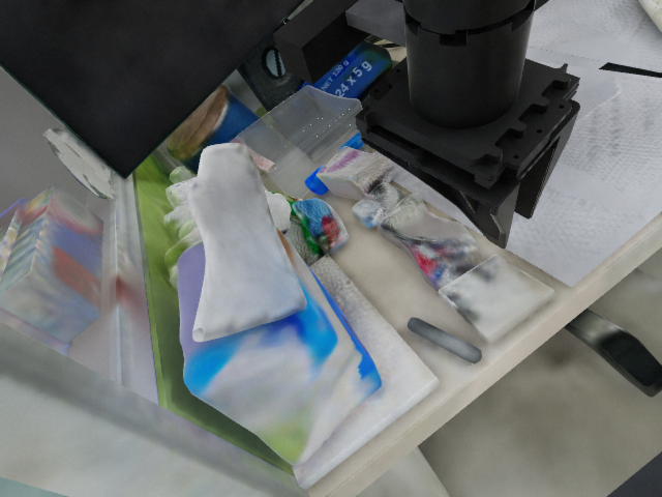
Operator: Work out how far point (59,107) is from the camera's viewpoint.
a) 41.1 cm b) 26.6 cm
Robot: a
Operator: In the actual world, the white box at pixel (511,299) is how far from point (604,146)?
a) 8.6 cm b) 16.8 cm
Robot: b
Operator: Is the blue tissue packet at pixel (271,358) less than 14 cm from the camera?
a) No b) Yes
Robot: a
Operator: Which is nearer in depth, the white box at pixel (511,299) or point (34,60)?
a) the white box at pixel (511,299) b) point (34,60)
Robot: a
